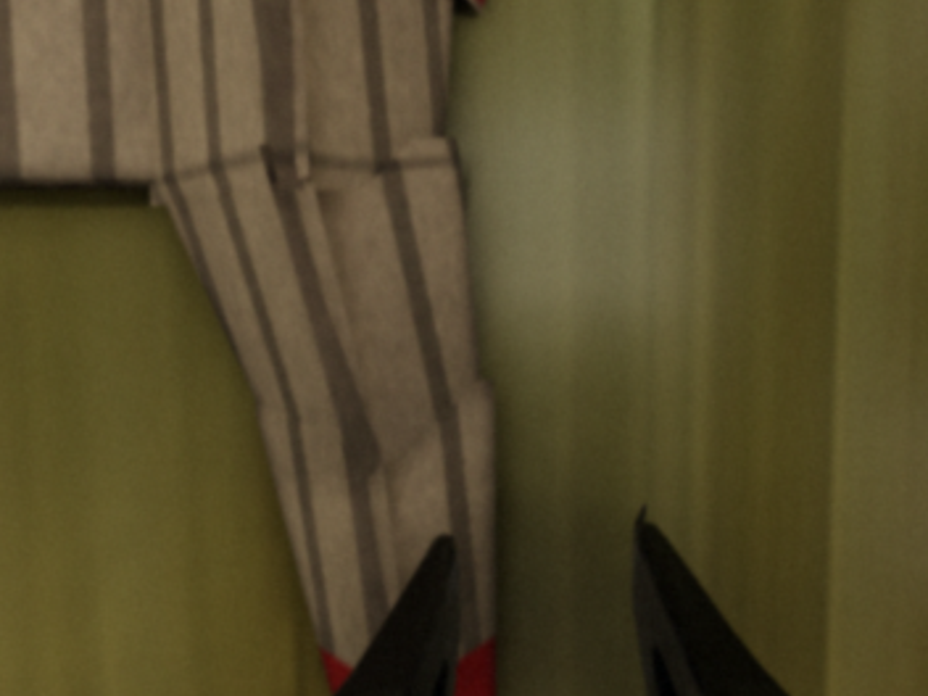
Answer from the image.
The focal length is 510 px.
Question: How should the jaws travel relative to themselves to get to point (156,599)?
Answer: Left: 123 mm, down: 70 mm, forward: 35 mm.

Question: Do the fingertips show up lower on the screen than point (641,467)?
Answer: Yes.

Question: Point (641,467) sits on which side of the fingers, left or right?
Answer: Right.

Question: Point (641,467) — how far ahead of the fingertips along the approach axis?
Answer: 54 mm.

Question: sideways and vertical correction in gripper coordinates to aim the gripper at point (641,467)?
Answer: Right: 32 mm, down: 32 mm.

